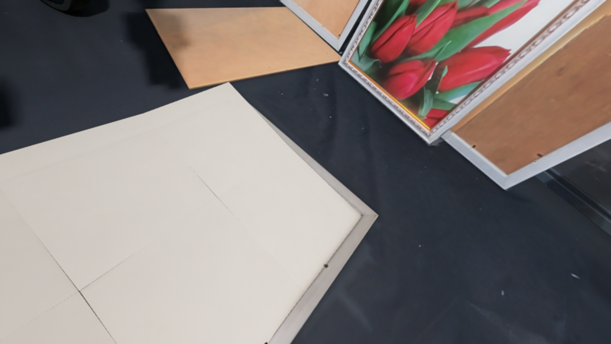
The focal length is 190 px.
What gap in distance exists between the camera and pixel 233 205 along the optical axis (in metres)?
0.267

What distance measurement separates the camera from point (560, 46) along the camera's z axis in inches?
12.75

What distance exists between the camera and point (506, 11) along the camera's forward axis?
0.324 m

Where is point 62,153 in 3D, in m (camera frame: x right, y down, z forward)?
(-0.286, -0.022, 0.221)

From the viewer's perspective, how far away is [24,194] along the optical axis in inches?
7.63

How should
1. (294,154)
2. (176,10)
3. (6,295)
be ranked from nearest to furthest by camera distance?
(6,295) → (294,154) → (176,10)

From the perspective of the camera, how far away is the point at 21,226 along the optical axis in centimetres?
18.3

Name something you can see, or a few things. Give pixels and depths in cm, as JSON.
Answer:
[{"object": "light brown backing board", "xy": [246, 35], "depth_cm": 53.9}]

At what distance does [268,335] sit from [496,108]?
22.62 inches

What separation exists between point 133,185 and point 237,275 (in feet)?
0.561

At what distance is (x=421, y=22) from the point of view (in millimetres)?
404

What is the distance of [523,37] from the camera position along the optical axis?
0.319 meters

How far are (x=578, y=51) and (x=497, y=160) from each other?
206 millimetres

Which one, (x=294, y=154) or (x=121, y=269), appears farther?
(x=294, y=154)

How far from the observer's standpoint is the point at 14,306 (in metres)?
0.158

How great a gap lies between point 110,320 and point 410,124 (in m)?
0.588

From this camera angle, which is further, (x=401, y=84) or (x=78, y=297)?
(x=401, y=84)

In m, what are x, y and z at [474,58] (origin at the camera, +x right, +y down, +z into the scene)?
(0.328, -0.220, 0.364)
